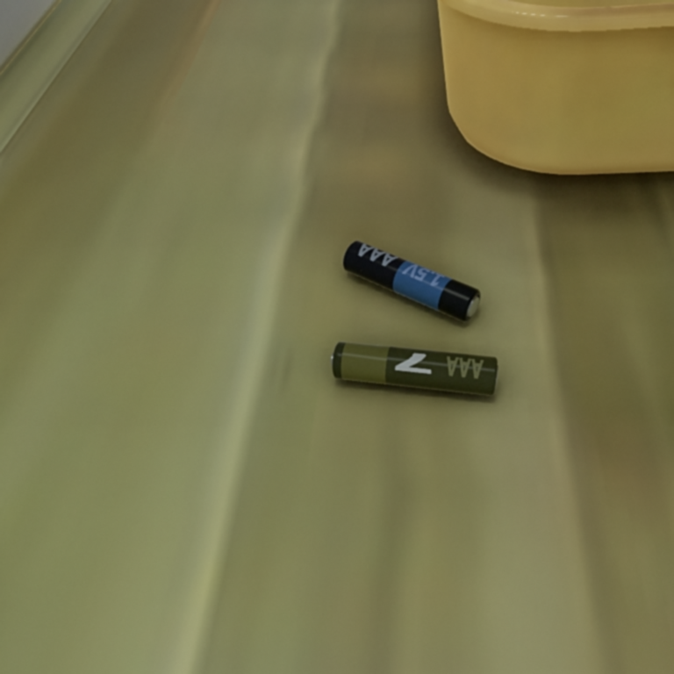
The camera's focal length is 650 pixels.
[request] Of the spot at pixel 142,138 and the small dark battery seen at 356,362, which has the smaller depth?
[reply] It looks like the small dark battery seen at 356,362 is nearer.
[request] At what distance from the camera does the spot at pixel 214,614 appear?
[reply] Roughly 0.146 metres from the viewpoint.
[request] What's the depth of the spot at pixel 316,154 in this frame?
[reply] Estimated at 0.256 metres.
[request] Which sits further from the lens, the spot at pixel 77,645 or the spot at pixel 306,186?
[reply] The spot at pixel 306,186, by depth.
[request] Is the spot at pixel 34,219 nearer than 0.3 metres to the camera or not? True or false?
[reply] True
